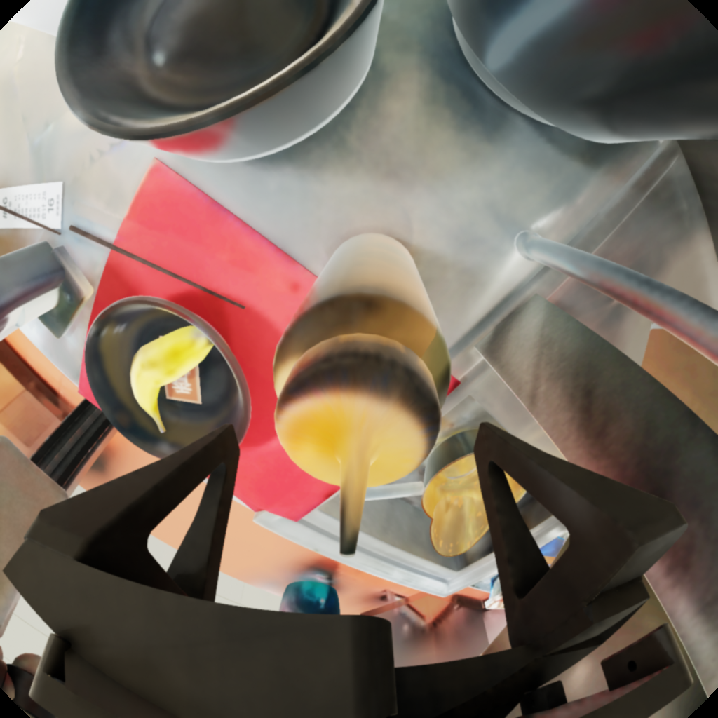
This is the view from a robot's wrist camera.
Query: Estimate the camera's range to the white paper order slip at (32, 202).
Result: ~23.9 centimeters
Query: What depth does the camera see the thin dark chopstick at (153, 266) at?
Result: ~28.9 centimeters
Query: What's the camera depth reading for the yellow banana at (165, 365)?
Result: ~30.0 centimeters
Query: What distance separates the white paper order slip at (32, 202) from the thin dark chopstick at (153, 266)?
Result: ~22.2 centimeters
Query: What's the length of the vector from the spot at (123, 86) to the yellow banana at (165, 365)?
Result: ~25.5 centimeters
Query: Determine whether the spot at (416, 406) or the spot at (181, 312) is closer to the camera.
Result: the spot at (416, 406)
